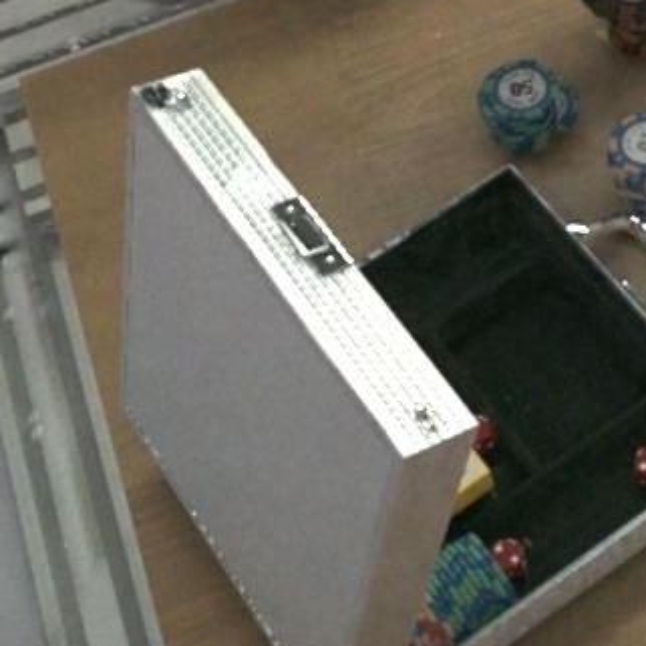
Estimate the depth separation of the spot at pixel column 145, row 522 relative to the spot at pixel column 256, row 256.
~8.7 inches
Estimate the depth separation of the blue green poker chip near column 524, row 101 relative to the spot at pixel column 212, row 103.
~8.1 inches
How far is the spot at pixel column 477, row 143 from where the picture was taken?
~33.5 inches
